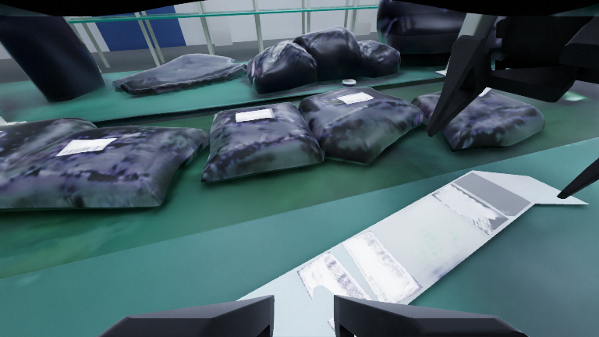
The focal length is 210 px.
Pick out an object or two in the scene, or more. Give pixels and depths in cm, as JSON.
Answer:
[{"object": "white label backing strip", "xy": [417, 232], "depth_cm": 19.4}, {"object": "labelled black packet", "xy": [118, 161], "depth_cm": 25.6}]

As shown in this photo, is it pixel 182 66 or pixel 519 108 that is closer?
pixel 519 108

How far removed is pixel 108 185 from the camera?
0.786ft

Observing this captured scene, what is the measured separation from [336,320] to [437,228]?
0.15 metres

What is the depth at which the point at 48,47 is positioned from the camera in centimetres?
44.5

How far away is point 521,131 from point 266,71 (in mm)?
459

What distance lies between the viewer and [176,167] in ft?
0.94

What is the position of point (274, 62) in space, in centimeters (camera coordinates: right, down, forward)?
(-5.4, -23.3, 46.3)

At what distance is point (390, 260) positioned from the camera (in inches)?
6.79

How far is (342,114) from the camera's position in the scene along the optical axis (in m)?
0.33

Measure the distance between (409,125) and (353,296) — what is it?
0.30 m

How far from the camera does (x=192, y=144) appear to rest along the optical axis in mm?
316

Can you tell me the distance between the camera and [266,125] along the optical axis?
0.32m

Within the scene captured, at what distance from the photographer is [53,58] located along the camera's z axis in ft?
1.50

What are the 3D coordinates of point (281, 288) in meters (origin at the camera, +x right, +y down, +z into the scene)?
(-0.014, 0.091, 0.160)

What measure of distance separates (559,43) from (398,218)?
177 millimetres

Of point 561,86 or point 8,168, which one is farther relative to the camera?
point 8,168

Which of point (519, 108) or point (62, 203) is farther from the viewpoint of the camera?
point (519, 108)
